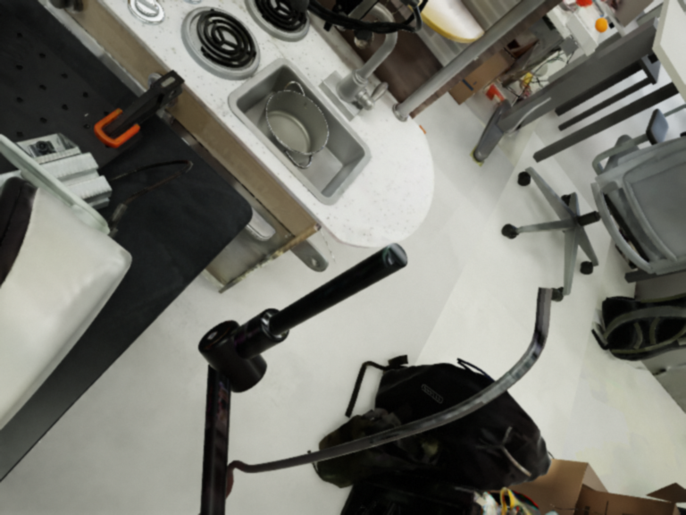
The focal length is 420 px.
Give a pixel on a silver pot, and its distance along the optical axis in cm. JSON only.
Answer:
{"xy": [304, 127], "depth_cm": 85.7}

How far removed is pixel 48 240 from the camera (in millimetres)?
254

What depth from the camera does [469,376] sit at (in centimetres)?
114.2

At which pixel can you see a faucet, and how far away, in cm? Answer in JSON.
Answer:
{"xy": [363, 72], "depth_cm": 77.6}

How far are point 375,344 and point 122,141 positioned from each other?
1135 millimetres

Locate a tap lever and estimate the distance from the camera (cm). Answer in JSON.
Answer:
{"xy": [363, 101], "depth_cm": 81.6}

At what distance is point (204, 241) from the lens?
1.551 ft

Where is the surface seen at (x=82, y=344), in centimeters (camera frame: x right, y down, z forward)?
(-23.5, 7.9, 38.4)

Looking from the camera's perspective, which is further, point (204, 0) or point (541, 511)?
point (541, 511)

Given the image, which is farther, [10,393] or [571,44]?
[571,44]

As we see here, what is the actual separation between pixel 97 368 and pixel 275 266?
3.037ft

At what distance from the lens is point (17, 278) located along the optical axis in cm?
23.9

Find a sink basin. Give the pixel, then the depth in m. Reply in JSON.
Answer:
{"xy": [247, 105], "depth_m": 0.783}

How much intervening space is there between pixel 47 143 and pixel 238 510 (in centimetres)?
99.9

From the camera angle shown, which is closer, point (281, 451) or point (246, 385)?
point (246, 385)

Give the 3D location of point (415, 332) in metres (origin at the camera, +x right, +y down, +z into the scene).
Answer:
(0.266, 0.272, 1.549)

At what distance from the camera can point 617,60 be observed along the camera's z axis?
1749mm

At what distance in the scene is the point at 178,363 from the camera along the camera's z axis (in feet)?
3.550

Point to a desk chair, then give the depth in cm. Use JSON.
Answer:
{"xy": [635, 187], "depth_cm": 161.6}

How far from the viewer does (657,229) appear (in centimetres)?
163.2

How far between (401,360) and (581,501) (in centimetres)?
70.1

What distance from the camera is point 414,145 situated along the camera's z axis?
36.85 inches
